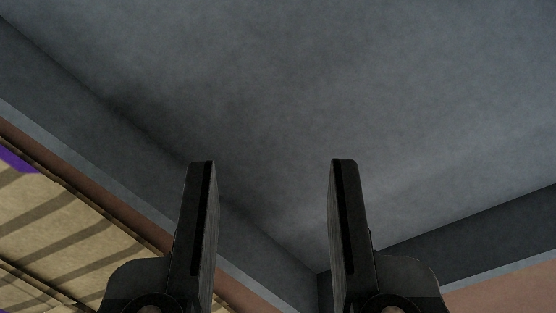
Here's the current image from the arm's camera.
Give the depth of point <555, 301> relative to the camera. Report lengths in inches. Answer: 13.4 in
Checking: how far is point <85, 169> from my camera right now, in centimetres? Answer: 20.2 cm
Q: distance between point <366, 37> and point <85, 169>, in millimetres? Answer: 125 mm
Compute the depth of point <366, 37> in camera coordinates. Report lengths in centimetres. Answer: 19.7 cm
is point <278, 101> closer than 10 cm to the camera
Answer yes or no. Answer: no
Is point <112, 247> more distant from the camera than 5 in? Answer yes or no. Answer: yes
